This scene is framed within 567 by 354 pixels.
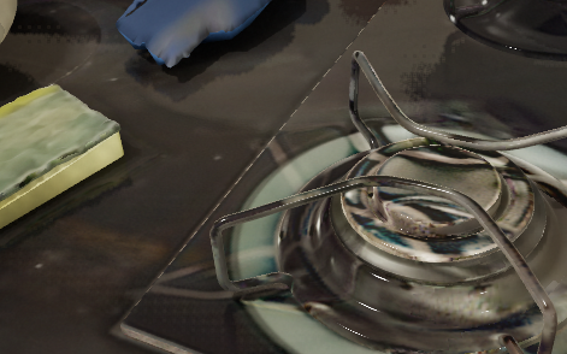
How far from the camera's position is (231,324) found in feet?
1.413

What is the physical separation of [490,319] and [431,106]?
0.172 metres

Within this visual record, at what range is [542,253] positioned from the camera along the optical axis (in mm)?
432

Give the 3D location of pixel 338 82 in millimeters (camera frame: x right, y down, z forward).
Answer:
(34, -58, 580)

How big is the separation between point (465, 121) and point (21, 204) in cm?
25.4

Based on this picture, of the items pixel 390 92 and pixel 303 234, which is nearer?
pixel 303 234

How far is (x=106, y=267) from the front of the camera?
0.477m

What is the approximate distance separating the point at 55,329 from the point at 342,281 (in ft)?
0.460

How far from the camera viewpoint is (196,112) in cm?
58.0

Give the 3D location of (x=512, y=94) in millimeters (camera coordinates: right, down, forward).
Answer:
(133, -48, 557)

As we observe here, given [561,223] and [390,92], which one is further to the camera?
[390,92]

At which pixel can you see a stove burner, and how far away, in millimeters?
[447, 271], 416 millimeters

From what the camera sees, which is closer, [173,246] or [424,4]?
[173,246]

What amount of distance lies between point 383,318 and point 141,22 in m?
0.301

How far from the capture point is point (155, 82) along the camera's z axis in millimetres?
611

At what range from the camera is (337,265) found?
1.441 ft

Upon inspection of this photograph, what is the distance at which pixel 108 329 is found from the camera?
0.444 metres

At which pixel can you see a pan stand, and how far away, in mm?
(438, 190), 416 mm

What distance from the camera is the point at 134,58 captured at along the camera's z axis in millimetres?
636
